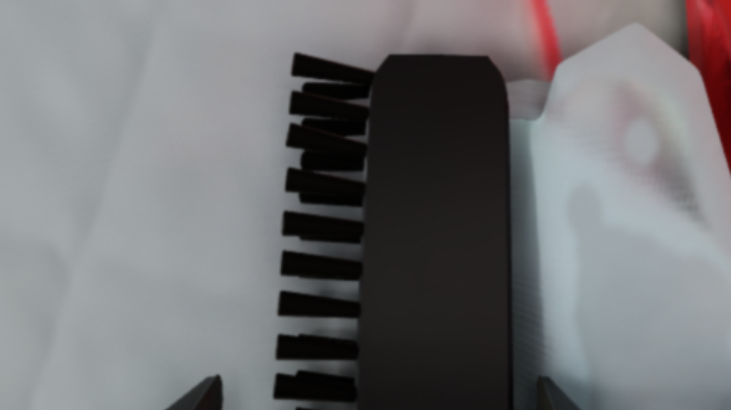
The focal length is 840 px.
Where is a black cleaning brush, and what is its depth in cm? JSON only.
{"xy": [408, 271], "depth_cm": 13.3}
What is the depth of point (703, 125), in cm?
13.0
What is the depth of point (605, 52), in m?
0.136
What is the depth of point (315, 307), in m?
0.131
